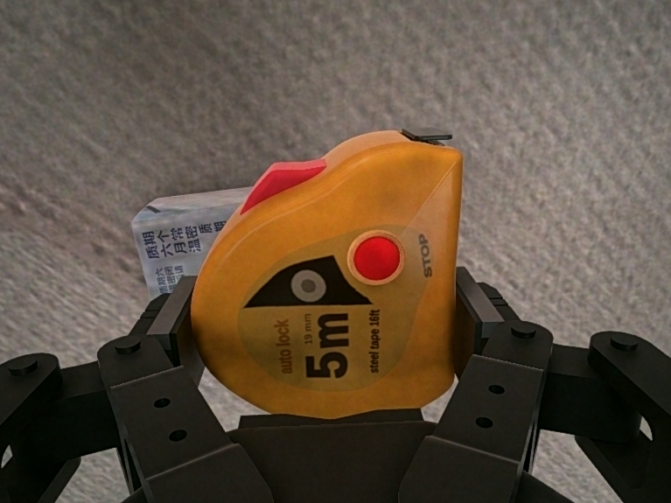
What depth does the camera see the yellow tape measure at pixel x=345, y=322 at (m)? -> The yellow tape measure at pixel x=345, y=322 sits 0.13 m from the camera.
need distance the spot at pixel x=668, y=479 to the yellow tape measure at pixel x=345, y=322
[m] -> Going straight from the spot at pixel x=668, y=479 to the yellow tape measure at pixel x=345, y=322 covers 0.07 m.
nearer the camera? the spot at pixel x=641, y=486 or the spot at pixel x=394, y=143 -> When the spot at pixel x=641, y=486 and the spot at pixel x=394, y=143 are compared by distance to the camera, the closer is the spot at pixel x=641, y=486.
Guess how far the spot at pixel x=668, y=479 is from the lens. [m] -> The distance between the lens and the spot at pixel x=668, y=479 is 0.09 m.
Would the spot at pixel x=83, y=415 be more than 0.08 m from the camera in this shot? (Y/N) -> Y
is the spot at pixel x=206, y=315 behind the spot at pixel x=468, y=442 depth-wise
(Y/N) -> Y
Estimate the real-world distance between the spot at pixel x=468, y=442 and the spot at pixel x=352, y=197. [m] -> The spot at pixel x=352, y=197 lies at a distance from the spot at pixel x=468, y=442 of about 0.06 m.
